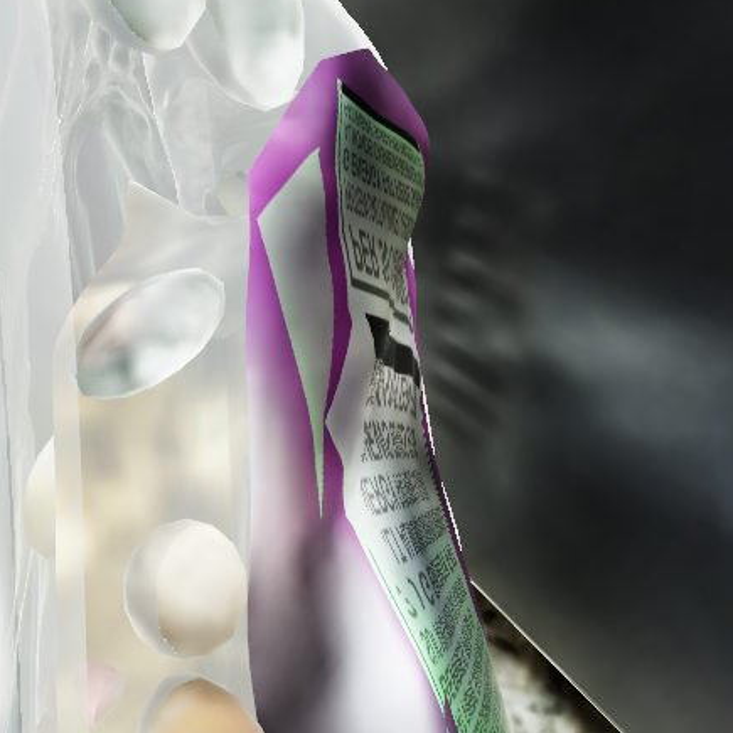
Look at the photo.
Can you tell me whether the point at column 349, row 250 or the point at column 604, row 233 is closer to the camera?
The point at column 349, row 250 sits closer.
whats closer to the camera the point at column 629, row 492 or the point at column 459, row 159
I'd say the point at column 629, row 492.
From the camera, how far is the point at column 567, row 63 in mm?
About 118mm.
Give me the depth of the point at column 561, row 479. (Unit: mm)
I'd say 137mm.
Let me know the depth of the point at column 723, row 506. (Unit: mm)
Looks like 106mm.
